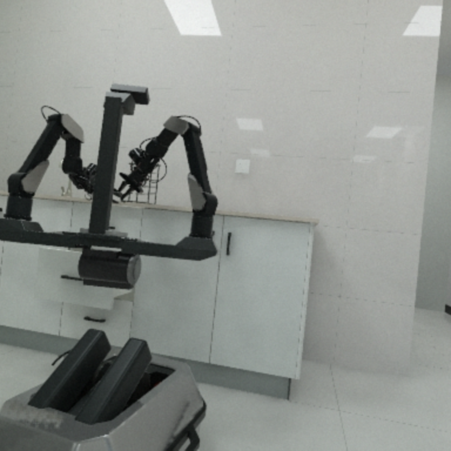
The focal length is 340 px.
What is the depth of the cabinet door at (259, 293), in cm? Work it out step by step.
Physical size ≈ 66.4 cm
Edges: (252, 371), (267, 219)
Apparent size = √((267 − 252)² + (371 − 219)²) = 153 px
Distance from the camera = focal length × physical size ÷ apparent size = 340 × 66.4 ÷ 153 = 147.6 cm
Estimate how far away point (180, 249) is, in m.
1.166
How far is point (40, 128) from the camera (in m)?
2.418
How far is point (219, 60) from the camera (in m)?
2.171
